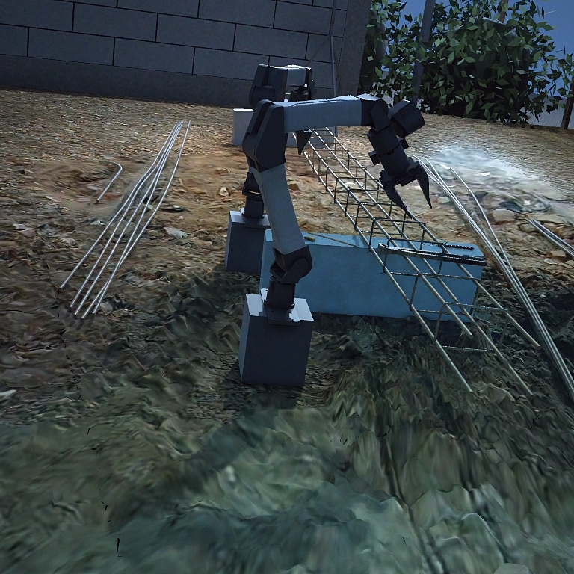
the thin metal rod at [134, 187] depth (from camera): 11.2 feet
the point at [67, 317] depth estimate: 6.8 feet
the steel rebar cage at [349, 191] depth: 8.4 feet
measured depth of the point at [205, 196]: 11.8 feet
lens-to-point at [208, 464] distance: 4.9 feet
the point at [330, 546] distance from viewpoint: 4.3 feet
